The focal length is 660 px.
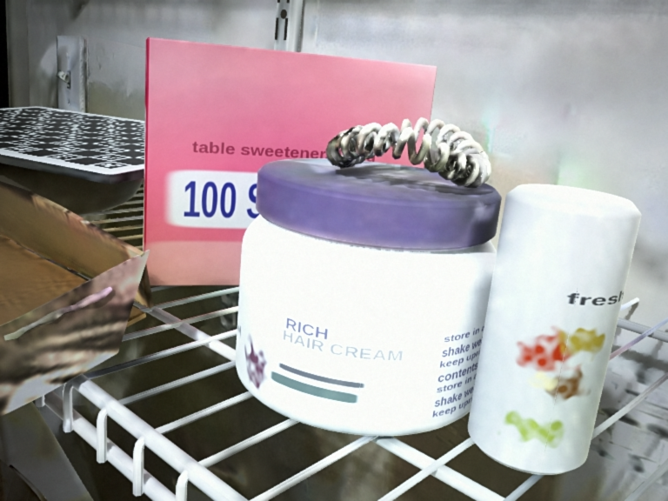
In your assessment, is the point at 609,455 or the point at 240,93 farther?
the point at 609,455

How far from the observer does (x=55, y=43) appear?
94.9cm

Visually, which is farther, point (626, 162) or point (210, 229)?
point (626, 162)

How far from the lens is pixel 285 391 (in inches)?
9.45

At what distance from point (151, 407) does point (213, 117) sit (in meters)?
0.643

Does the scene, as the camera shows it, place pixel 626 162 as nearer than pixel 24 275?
No

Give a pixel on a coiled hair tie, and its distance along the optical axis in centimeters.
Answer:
[370,141], 23.7 centimeters

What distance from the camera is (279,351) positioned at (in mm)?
238

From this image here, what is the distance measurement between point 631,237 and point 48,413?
45.21 inches

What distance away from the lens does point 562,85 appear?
0.454 metres

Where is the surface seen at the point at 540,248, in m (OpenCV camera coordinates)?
(0.064, -0.001, 0.206)

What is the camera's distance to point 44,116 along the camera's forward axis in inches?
23.82

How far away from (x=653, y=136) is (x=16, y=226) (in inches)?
15.13

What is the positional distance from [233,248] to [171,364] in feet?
1.703

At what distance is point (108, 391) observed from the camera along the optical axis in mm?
982

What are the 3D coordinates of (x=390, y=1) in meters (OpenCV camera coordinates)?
(0.046, -0.205, 0.543)

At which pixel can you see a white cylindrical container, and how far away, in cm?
(546, 344), 21.0 cm

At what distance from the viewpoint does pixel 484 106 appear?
0.497 meters

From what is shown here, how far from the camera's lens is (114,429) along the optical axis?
0.984m
